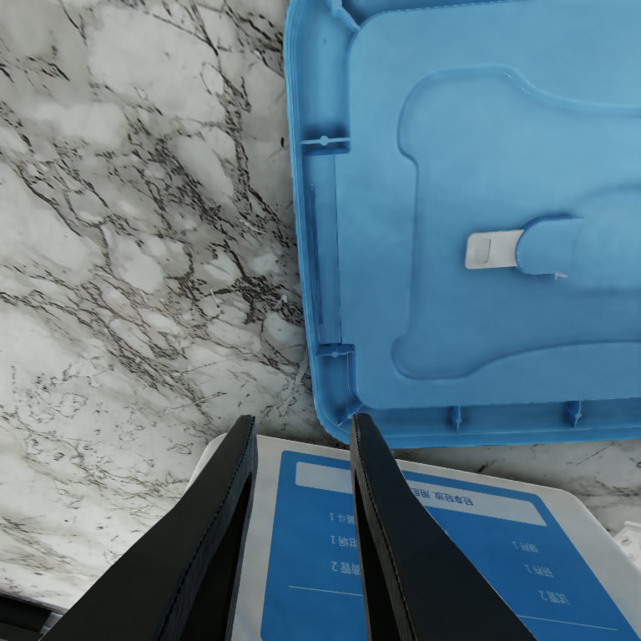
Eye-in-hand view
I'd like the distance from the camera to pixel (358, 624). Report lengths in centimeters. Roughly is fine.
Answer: approximately 14 centimeters
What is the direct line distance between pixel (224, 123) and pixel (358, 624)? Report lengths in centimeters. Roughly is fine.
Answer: approximately 22 centimeters
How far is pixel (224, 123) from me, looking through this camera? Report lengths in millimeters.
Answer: approximately 160 millimeters
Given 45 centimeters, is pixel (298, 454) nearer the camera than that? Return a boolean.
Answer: true
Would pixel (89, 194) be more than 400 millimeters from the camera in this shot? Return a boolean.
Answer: false
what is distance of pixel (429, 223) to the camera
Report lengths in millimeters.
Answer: approximately 173 millimeters
